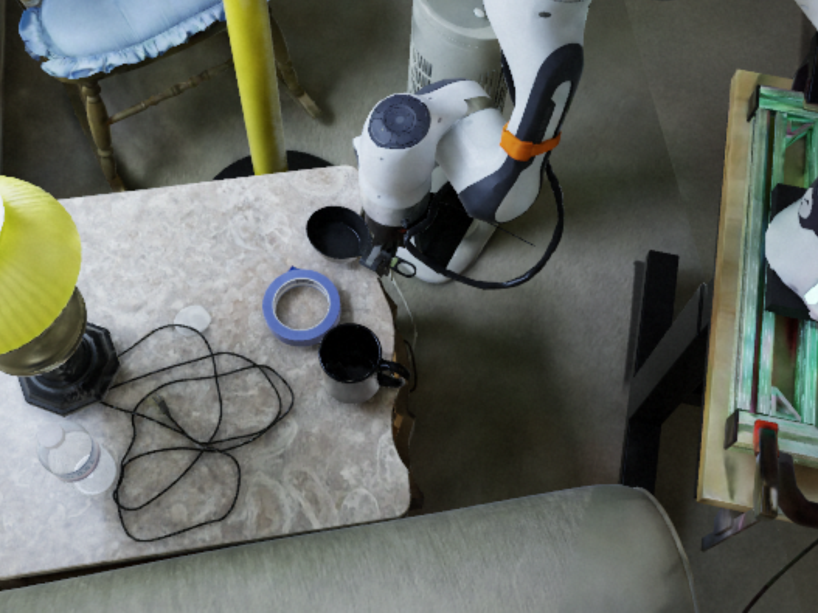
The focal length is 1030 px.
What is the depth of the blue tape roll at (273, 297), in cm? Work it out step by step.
Real span ≈ 11.0 cm
Opposite edges: (273, 334), (328, 279)
Span in pixels = √((328 − 273)² + (334 − 279)²) = 78 px
Distance = focal length × real span ÷ span in pixels = 1030 × 11.0 ÷ 78 = 145.3 cm
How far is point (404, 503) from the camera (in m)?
1.343
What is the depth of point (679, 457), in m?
1.938
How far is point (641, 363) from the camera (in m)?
1.900
